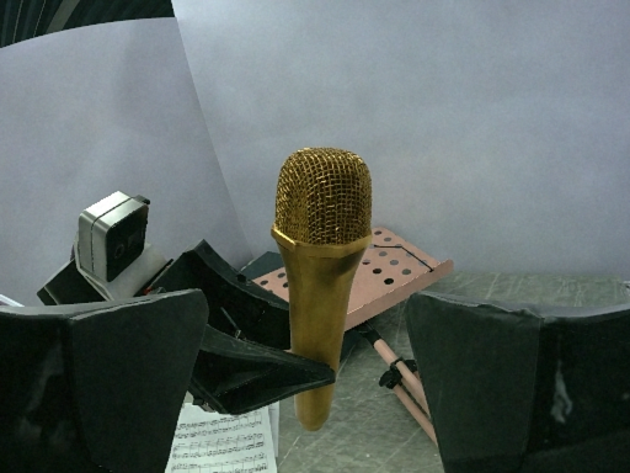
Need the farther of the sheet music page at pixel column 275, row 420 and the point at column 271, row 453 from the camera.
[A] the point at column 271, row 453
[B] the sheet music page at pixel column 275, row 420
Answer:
[B]
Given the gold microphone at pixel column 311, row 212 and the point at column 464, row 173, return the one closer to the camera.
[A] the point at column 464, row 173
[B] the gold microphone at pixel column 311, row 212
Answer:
[B]
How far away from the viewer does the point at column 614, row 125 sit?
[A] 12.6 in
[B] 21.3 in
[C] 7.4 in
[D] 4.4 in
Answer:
[A]
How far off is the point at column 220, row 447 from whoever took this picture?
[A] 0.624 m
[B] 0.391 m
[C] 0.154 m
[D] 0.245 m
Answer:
[B]
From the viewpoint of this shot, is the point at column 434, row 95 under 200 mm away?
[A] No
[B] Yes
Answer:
[A]
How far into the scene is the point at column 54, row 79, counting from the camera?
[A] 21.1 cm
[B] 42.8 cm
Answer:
[B]
